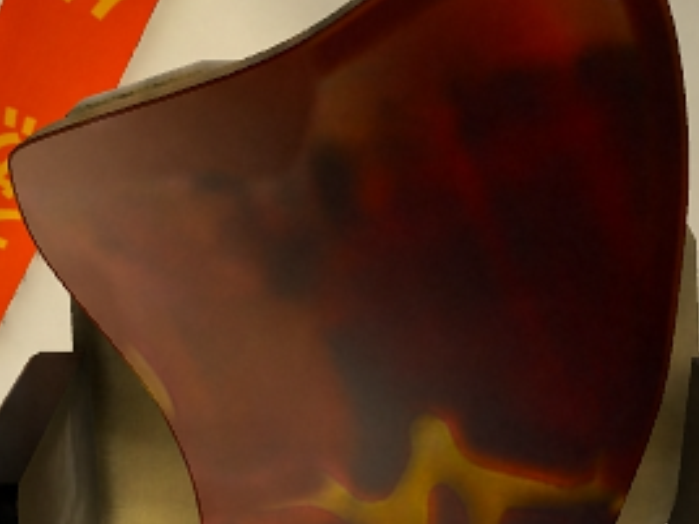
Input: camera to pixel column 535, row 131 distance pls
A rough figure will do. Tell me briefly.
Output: Pixel column 535, row 131 lies at roughly 5in from the camera.
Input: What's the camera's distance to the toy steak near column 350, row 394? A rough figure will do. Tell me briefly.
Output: In this image, the depth of the toy steak near column 350, row 394 is roughly 5in.
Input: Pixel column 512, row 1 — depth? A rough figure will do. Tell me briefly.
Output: Pixel column 512, row 1 sits 4in from the camera.
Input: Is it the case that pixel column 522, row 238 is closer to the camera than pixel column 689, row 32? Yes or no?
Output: yes
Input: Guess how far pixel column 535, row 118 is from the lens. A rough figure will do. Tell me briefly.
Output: From the lens, pixel column 535, row 118 is about 5in away.
